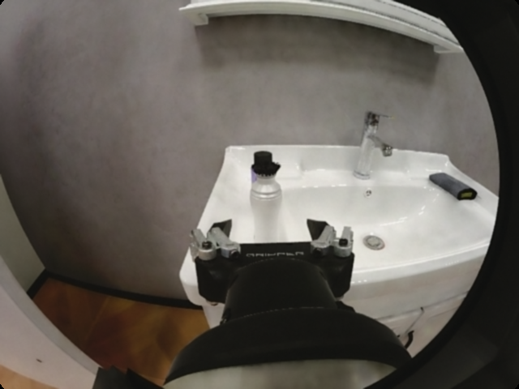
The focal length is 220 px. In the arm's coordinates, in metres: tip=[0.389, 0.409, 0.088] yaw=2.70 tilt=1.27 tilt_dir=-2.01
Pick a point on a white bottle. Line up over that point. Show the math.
White bottle: pixel (263, 203)
Going straight down, the gripper lands at: (269, 277)
Offset right in the picture ≈ -0.007 m
Offset up in the picture ≈ 0.031 m
Picture right, in the arm's axes = (cos(yaw), sin(yaw)) = (cos(2.70), sin(2.70)) = (-0.904, 0.427)
Picture up, in the arm's axes = (-sin(yaw), cos(yaw)) = (-0.427, -0.904)
Move = offset right × picture right + offset up × picture up = -0.007 × (-0.904, 0.427) + 0.031 × (-0.427, -0.904) = (-0.007, -0.031) m
New position = tip + move = (0.389, 0.409) + (-0.007, -0.031) = (0.382, 0.378) m
Distance to move = √((-0.007)² + (-0.031)²) = 0.032 m
Lined up to begin with (within 0.02 m)? 0.032 ≥ 0.02, so no
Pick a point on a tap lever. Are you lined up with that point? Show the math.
Tap lever: pixel (367, 117)
Going straight down, the gripper lands at: (269, 277)
Offset right in the picture ≈ 0.269 m
Offset up in the picture ≈ 0.347 m
Picture right, in the arm's axes = (cos(yaw), sin(yaw)) = (cos(2.70), sin(2.70)) = (-0.904, 0.427)
Picture up, in the arm's axes = (-sin(yaw), cos(yaw)) = (-0.427, -0.904)
Move = offset right × picture right + offset up × picture up = 0.269 × (-0.904, 0.427) + 0.347 × (-0.427, -0.904) = (-0.391, -0.199) m
New position = tip + move = (0.389, 0.409) + (-0.391, -0.199) = (-0.002, 0.210) m
Distance to move = √((-0.391)² + (-0.199)²) = 0.439 m
Lined up (within 0.02 m)? 0.439 ≥ 0.02, so no
